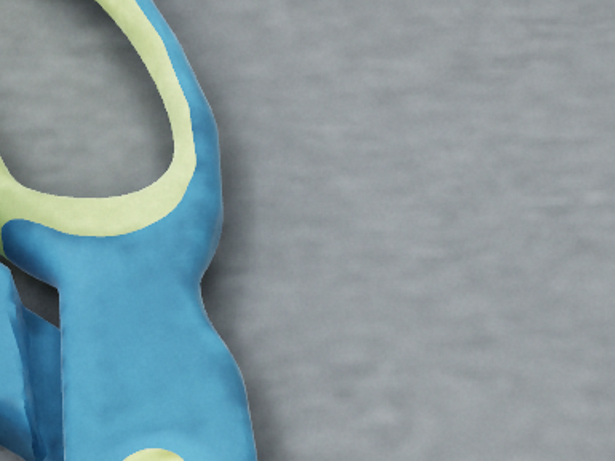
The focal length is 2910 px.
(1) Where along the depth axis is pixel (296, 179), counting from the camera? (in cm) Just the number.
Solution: 36.7
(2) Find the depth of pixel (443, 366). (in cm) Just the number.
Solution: 34.2
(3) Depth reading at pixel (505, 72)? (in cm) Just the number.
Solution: 38.0
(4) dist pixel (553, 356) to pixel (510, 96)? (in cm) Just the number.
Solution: 4.7
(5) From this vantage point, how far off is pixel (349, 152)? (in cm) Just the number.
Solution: 37.0
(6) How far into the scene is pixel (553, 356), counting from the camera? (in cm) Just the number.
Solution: 34.2
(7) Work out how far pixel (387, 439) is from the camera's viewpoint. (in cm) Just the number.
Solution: 33.4
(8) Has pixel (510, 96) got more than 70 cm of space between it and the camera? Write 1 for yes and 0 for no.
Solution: 0
